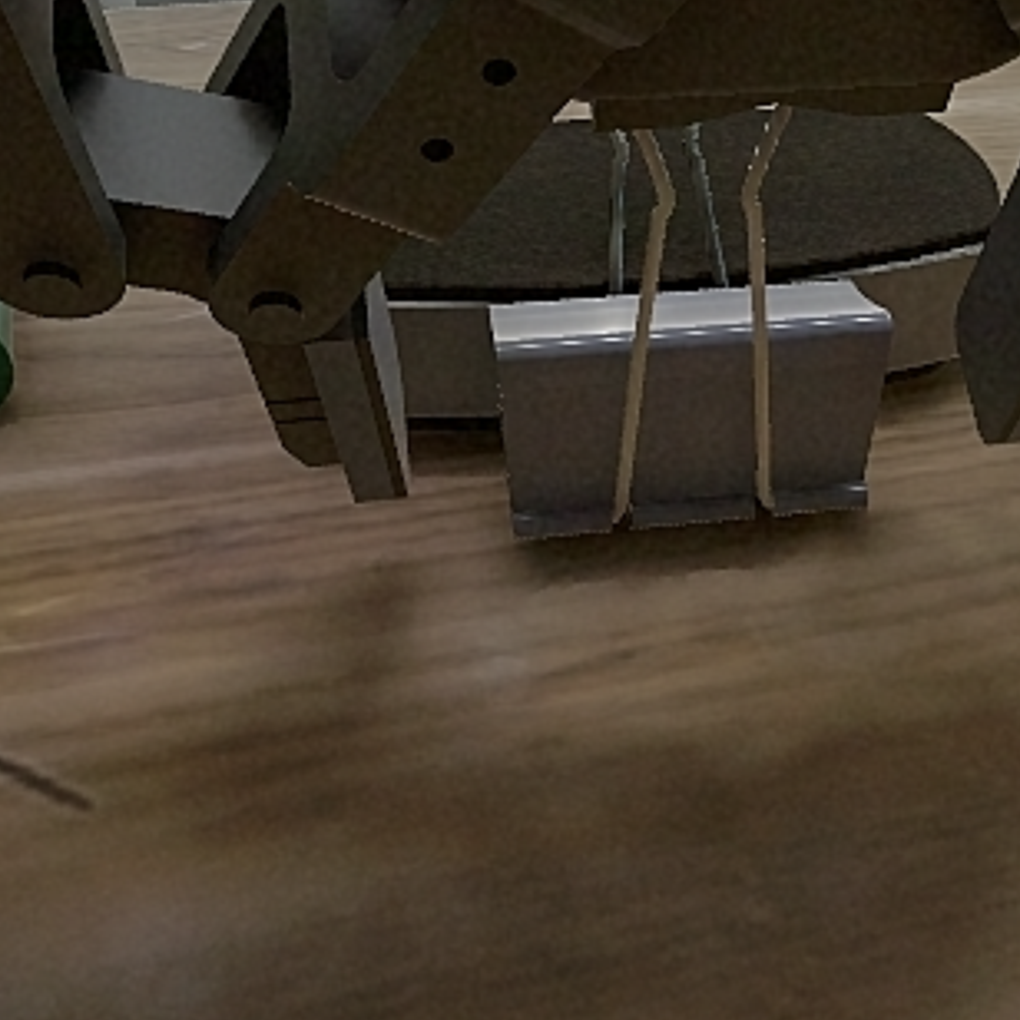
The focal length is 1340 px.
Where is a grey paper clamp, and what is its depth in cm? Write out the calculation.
Pixel: (607, 372)
Edges: (493, 342), (870, 301)
Size in pixels = √((870 - 493)² + (342 - 301)²) = 379 px
True size ≈ 5.1 cm
Distance from the camera = focal length × true size / size in pixels = 1340 × 5.1 / 379 = 18.0 cm
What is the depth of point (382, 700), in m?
0.167
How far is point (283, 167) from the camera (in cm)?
11.2
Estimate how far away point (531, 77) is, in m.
0.098
